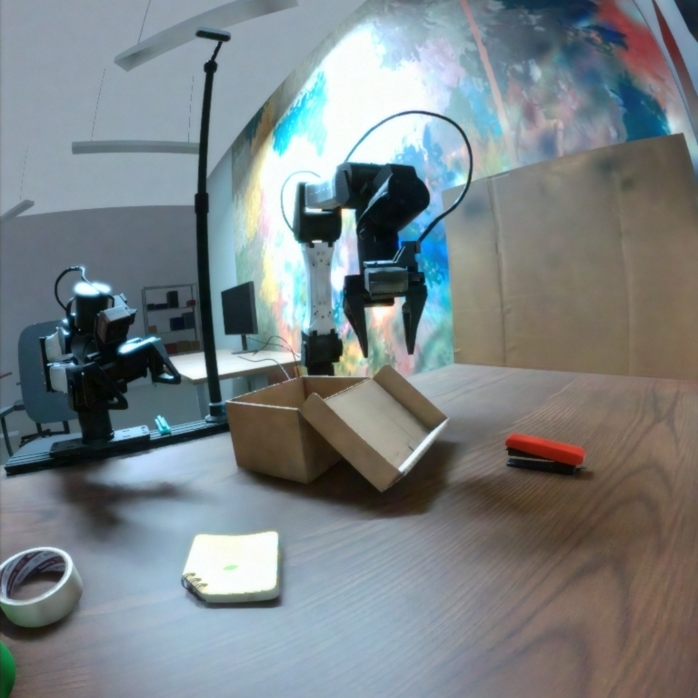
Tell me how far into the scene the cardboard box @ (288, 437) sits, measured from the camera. around 42.3 centimetres
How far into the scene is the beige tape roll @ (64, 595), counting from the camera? around 16.7 centimetres
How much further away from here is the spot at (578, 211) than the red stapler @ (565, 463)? around 42.1 centimetres
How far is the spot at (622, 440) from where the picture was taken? around 39.6 centimetres
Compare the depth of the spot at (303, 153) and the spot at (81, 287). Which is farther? the spot at (303, 153)
